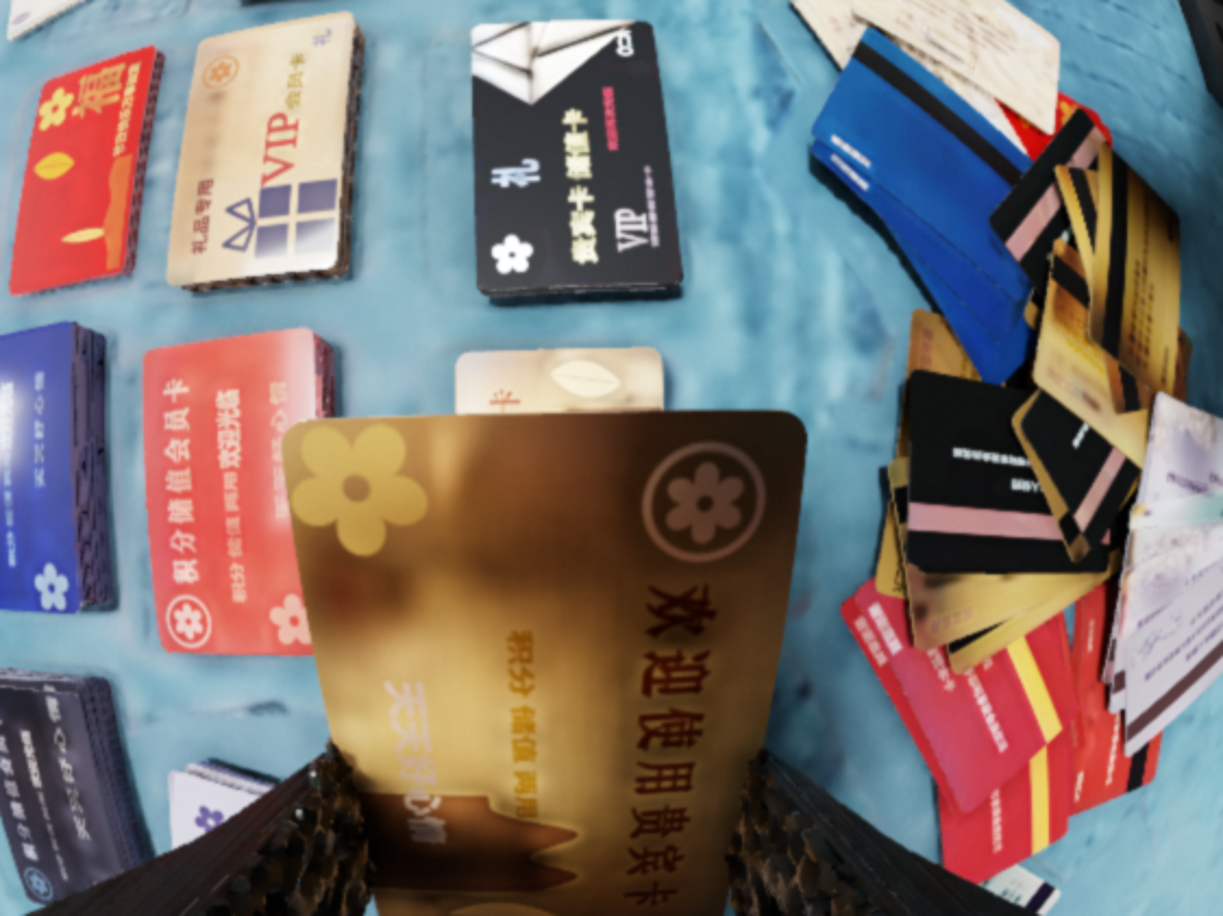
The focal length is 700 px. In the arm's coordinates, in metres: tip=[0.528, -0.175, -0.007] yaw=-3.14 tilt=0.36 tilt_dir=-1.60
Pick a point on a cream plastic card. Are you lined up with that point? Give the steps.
Cream plastic card: at (960, 31)
Going straight down, the gripper lands at: (553, 640)
Offset right in the image ≈ 0.142 m
Offset up in the image ≈ 0.201 m
Image right, in the arm's axes = (cos(yaw), sin(yaw)) = (cos(-3.14), sin(-3.14)) = (-1.000, -0.002)
Image up, in the arm's axes = (-sin(yaw), cos(yaw)) = (0.002, -1.000)
Move = offset right × image right + offset up × image up = 0.142 × (-1.000, -0.002) + 0.201 × (0.002, -1.000) = (-0.142, -0.201) m
Target = tip + move = (0.528, -0.175) + (-0.142, -0.201) = (0.386, -0.376) m
Length of the move = √((-0.142)² + (-0.201)²) = 0.246 m
Lined up (within 0.02 m)? 0.246 ≥ 0.02, so no
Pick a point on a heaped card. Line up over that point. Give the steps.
Heaped card: at (1006, 690)
Going straight down, the gripper lands at: (553, 640)
Offset right in the image ≈ 0.140 m
Offset up in the image ≈ -0.021 m
Image right, in the arm's axes = (cos(yaw), sin(yaw)) = (cos(-3.14), sin(-3.14)) = (-1.000, -0.002)
Image up, in the arm's axes = (-sin(yaw), cos(yaw)) = (0.002, -1.000)
Move = offset right × image right + offset up × image up = 0.140 × (-1.000, -0.002) + (-0.021) × (0.002, -1.000) = (-0.140, 0.021) m
Target = tip + move = (0.528, -0.175) + (-0.140, 0.021) = (0.388, -0.154) m
Length of the move = √((-0.140)² + 0.021²) = 0.142 m
Lined up before the move (within 0.02 m)? 0.142 ≥ 0.02, so no
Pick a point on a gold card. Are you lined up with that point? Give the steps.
Gold card: at (1145, 286)
Going straight down, the gripper lands at: (553, 640)
Offset right in the image ≈ 0.208 m
Offset up in the image ≈ 0.112 m
Image right, in the arm's axes = (cos(yaw), sin(yaw)) = (cos(-3.14), sin(-3.14)) = (-1.000, -0.002)
Image up, in the arm's axes = (-sin(yaw), cos(yaw)) = (0.002, -1.000)
Move = offset right × image right + offset up × image up = 0.208 × (-1.000, -0.002) + 0.112 × (0.002, -1.000) = (-0.208, -0.112) m
Target = tip + move = (0.528, -0.175) + (-0.208, -0.112) = (0.320, -0.287) m
Length of the move = √((-0.208)² + (-0.112)²) = 0.236 m
Lined up (within 0.02 m)? 0.236 ≥ 0.02, so no
